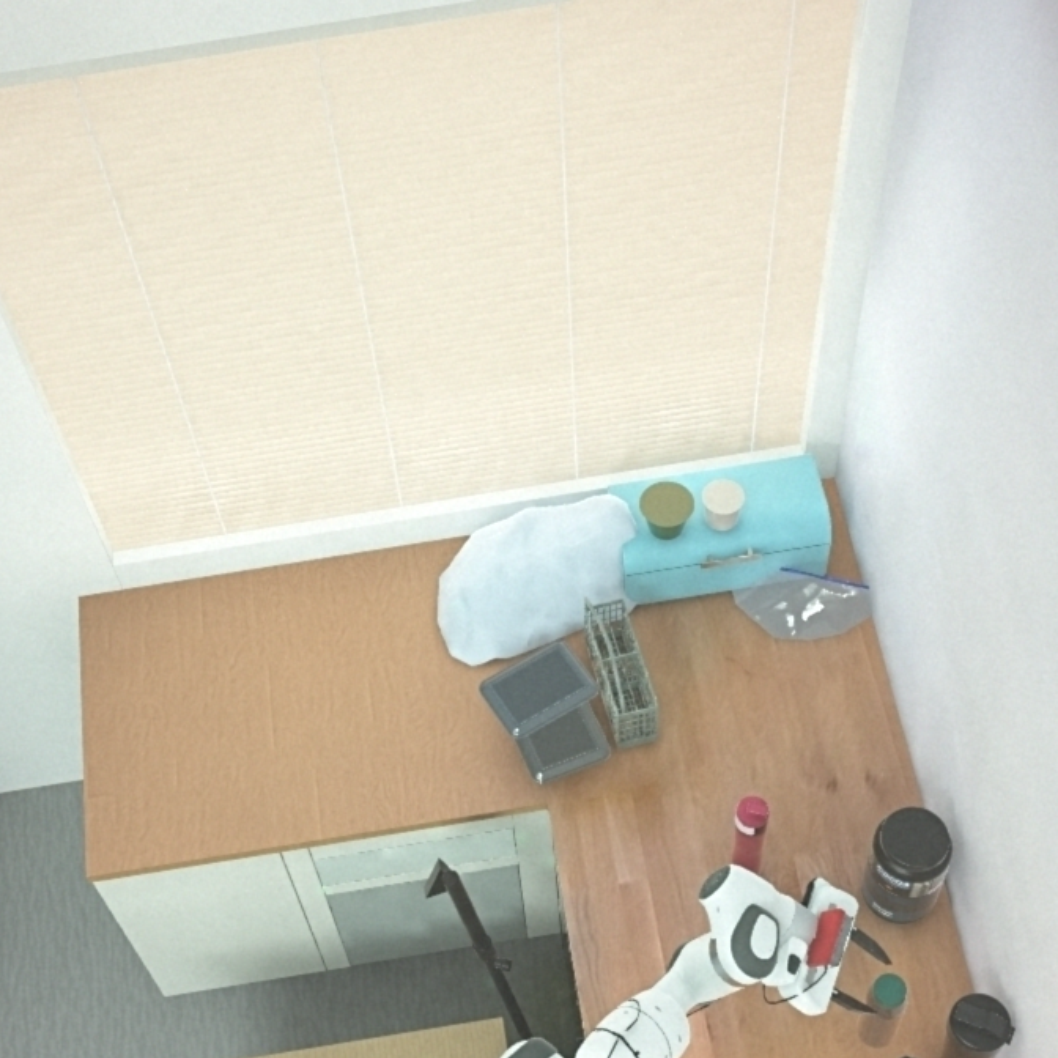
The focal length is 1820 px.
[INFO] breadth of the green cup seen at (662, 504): 10 cm.
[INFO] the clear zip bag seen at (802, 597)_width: 13 cm.
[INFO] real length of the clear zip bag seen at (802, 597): 26 cm.
